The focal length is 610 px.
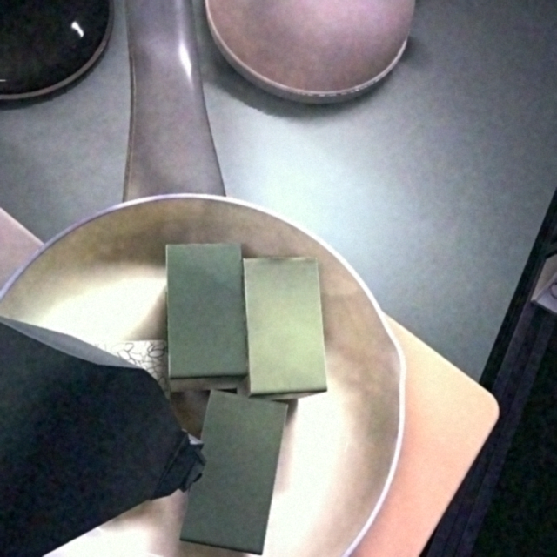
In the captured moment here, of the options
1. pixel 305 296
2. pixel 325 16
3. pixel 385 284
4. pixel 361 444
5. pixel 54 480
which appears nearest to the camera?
pixel 54 480

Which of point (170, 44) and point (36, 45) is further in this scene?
point (36, 45)

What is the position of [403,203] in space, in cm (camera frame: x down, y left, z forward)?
(-4.4, -7.3, 35.3)

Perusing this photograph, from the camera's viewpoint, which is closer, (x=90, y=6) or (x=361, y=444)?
(x=361, y=444)

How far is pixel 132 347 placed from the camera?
171mm

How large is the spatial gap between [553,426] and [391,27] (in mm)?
223

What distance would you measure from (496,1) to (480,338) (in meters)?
0.234

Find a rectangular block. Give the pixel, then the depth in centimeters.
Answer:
(300, 359), 16.0 centimeters

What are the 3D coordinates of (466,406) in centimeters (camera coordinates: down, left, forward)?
(4.4, -6.5, 20.8)

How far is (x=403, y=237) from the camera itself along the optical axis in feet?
1.136

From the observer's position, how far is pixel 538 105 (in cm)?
38.9

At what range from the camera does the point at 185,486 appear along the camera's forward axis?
112 millimetres

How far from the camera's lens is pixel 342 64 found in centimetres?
33.2

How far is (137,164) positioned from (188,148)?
1.6 centimetres

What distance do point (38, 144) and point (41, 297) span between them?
0.574 feet

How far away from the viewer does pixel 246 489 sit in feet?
0.492

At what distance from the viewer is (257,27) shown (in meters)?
0.322

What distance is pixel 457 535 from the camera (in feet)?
0.954
